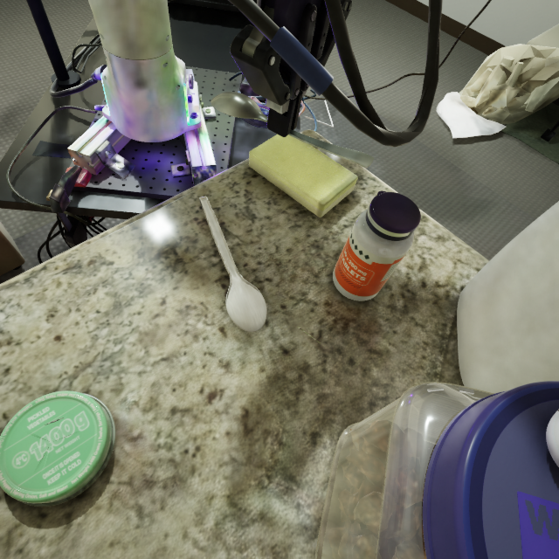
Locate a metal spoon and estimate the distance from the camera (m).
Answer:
(230, 100), 0.333 m

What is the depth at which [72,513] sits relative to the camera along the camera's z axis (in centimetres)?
23.8

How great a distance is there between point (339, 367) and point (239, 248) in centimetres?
15.4

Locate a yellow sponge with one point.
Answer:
(320, 173)

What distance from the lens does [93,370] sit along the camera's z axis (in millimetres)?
288

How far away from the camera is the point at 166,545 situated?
0.23 m

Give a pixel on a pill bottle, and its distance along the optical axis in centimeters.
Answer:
(358, 281), 32.2 centimeters

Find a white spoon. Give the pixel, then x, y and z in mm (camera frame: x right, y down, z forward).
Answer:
(251,307), at (-25, 25, 321)

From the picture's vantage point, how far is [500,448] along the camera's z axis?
12.3 cm

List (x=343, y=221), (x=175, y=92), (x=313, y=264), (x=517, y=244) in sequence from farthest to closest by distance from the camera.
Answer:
(x=175, y=92) > (x=343, y=221) > (x=313, y=264) > (x=517, y=244)

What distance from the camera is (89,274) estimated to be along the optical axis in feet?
1.09

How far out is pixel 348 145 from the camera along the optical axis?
79.83 inches

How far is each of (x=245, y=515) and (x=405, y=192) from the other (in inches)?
73.73

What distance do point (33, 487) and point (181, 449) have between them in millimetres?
93

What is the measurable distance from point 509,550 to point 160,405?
0.780ft

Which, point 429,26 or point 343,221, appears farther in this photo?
point 343,221

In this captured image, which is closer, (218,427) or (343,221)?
(218,427)

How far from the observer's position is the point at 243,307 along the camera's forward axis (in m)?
0.32

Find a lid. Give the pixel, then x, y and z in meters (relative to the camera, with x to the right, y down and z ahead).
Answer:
(79, 439), at (-0.138, 0.111, 0.246)

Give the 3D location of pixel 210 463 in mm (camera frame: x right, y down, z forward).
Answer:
(-51, 136, 263)

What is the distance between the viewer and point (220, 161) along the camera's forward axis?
74.7 centimetres

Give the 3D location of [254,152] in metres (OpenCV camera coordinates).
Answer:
(-0.029, -0.148, 0.416)
